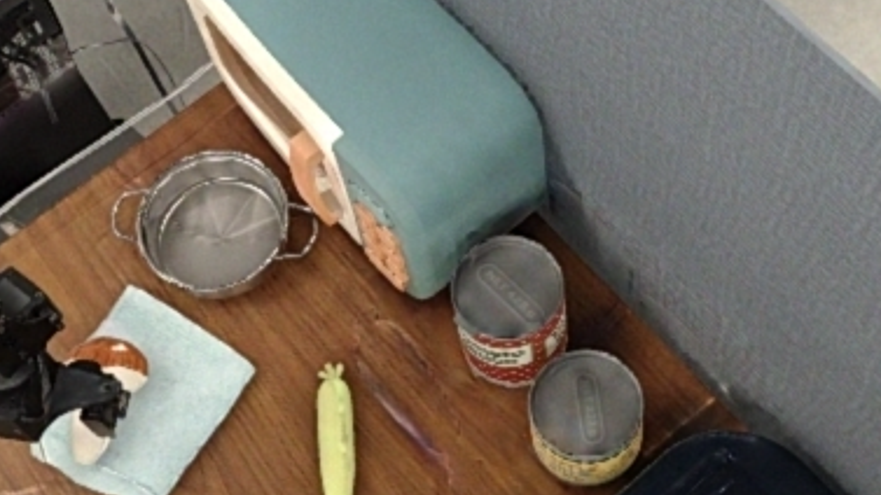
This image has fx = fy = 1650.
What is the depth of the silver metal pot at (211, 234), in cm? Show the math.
True span ≈ 10.1 cm
Opposite edges: (160, 277), (268, 169)
Span in the image = √((268 - 160)² + (277 - 169)²) = 153 px
Distance = focal length · true span / span in the image = 1650 · 10.1 / 153 = 108.9 cm
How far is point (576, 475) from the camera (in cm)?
97.5
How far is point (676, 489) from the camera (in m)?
0.94
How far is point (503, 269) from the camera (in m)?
0.98
